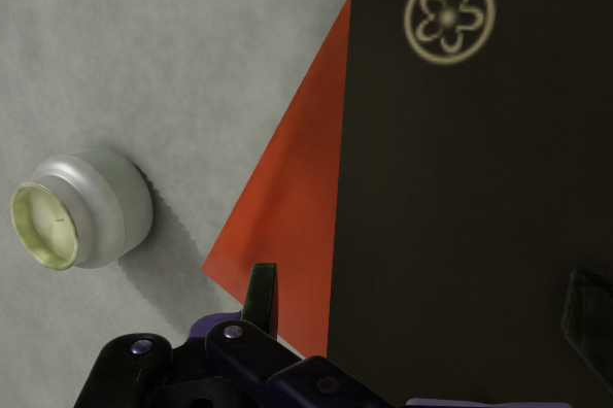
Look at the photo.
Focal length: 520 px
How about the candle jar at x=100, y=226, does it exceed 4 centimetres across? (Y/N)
Y.
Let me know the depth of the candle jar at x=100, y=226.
32.7 centimetres.
